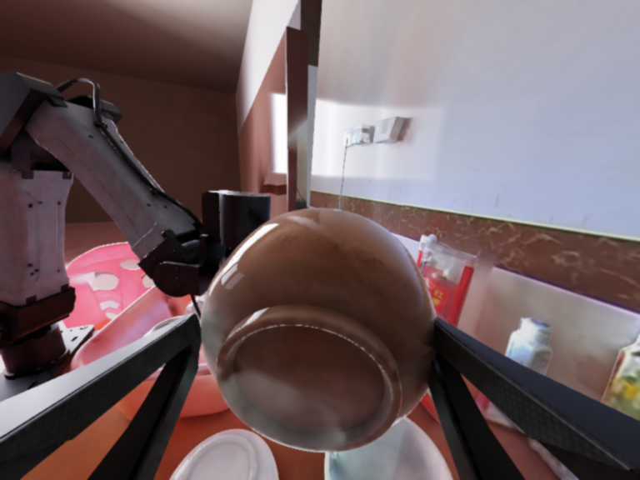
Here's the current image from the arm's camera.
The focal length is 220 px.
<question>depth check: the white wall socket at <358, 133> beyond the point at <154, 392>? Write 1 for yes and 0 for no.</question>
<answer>1</answer>
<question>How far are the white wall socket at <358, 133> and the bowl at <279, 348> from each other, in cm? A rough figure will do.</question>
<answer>They're about 84 cm apart.</answer>
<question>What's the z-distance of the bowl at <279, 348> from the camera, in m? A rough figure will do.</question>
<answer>0.08 m, roughly.</answer>
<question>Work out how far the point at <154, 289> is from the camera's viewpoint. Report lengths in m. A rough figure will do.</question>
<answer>The camera is 0.44 m from the point at <154, 289>.</answer>
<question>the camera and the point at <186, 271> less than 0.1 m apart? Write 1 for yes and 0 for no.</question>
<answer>0</answer>
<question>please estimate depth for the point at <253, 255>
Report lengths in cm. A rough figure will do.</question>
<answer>8 cm or so.</answer>
